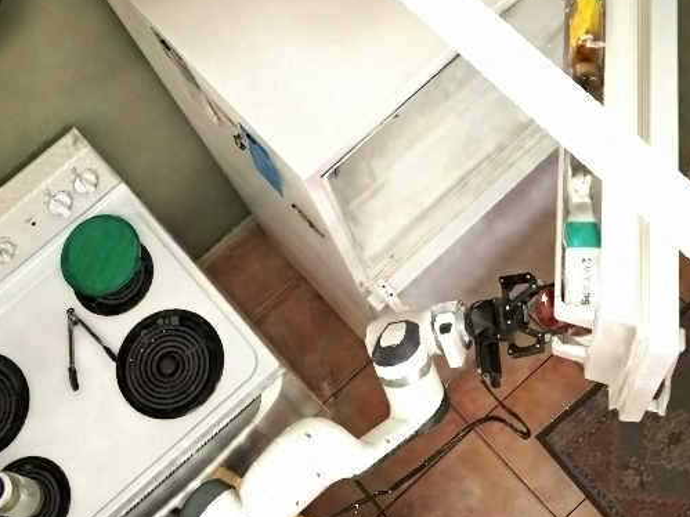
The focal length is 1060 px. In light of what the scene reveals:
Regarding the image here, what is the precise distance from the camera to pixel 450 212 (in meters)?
2.152

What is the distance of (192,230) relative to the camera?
3143 mm

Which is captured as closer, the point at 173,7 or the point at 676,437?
the point at 173,7

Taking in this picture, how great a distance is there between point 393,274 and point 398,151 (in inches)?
9.83

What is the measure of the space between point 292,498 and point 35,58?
1.084m

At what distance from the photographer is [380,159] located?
2.140 metres

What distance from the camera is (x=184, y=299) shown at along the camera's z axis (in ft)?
7.818

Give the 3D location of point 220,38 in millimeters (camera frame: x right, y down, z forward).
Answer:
(-200, -355, 1695)

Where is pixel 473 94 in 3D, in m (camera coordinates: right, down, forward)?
(0.262, -0.334, 2.150)

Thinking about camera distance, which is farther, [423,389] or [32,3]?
[32,3]

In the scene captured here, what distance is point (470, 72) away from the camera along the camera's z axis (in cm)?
216.6

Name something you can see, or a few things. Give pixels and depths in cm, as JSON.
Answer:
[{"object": "packaged food", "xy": [588, 50], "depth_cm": 173.9}, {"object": "green pot holder", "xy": [86, 264], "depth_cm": 243.6}]

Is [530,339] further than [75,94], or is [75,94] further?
[530,339]

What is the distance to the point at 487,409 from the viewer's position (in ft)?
10.070

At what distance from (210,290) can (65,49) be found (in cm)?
60.8

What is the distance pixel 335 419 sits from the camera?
10.268ft

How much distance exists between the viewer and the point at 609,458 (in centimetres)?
297.0

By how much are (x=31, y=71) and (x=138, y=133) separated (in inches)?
17.91
